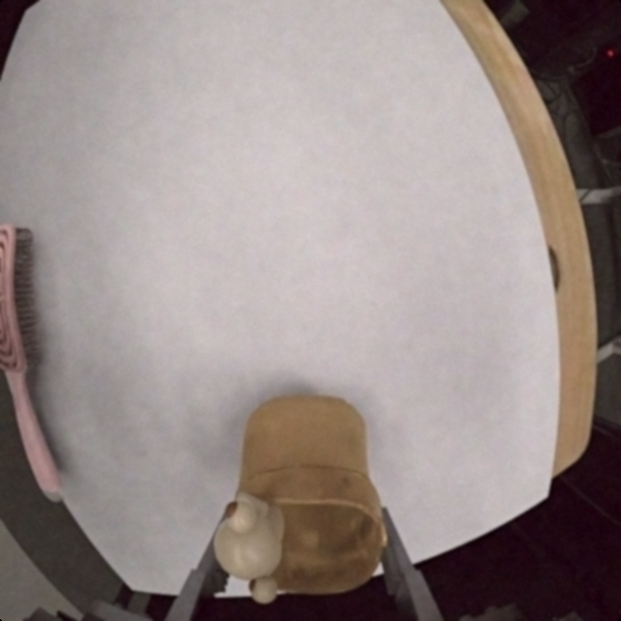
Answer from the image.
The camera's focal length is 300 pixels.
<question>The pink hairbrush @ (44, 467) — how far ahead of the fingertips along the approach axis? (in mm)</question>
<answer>36</answer>
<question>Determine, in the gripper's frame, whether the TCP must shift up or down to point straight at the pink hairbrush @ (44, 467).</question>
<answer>down</answer>
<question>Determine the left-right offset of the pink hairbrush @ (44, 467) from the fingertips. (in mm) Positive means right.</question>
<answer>-215</answer>
